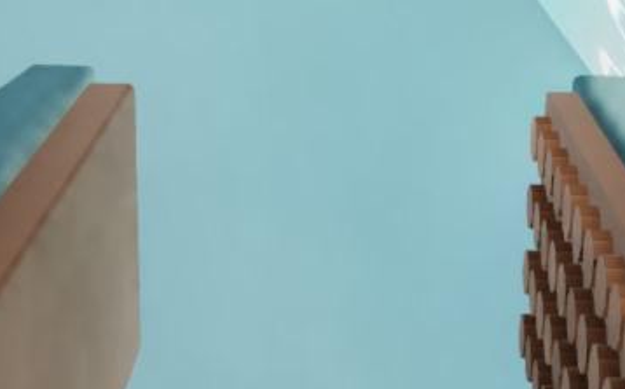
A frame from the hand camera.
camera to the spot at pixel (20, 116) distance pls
The camera is 9 cm from the spot at pixel (20, 116).
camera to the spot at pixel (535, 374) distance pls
The camera is 9 cm from the spot at pixel (535, 374).
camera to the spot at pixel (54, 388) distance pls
The camera is 7 cm from the spot at pixel (54, 388).
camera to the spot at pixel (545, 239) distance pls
The camera is 9 cm from the spot at pixel (545, 239).
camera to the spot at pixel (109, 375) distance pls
The camera is 9 cm from the spot at pixel (109, 375).
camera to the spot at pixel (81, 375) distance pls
The camera is 8 cm from the spot at pixel (81, 375).
